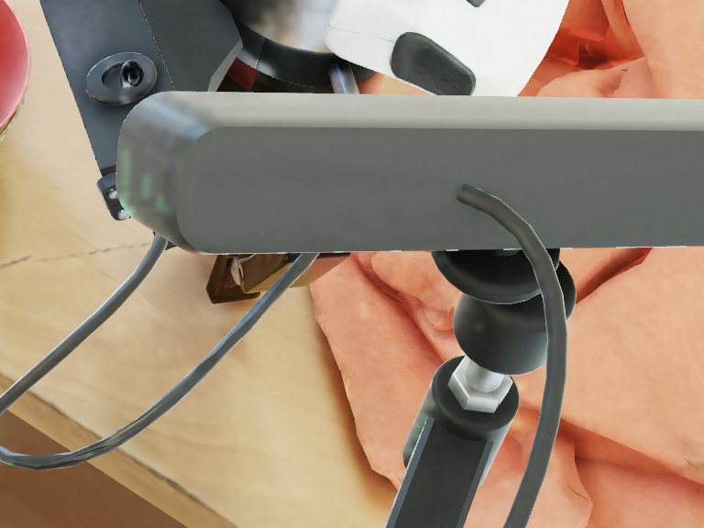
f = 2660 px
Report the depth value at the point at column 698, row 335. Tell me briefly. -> I'd estimate 1045 mm.
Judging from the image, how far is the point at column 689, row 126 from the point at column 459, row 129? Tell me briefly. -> 62 mm
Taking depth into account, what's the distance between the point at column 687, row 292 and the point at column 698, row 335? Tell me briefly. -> Looks like 18 mm.
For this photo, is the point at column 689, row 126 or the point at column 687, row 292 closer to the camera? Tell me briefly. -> The point at column 689, row 126, it seems.
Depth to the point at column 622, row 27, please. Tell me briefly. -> About 1157 mm.
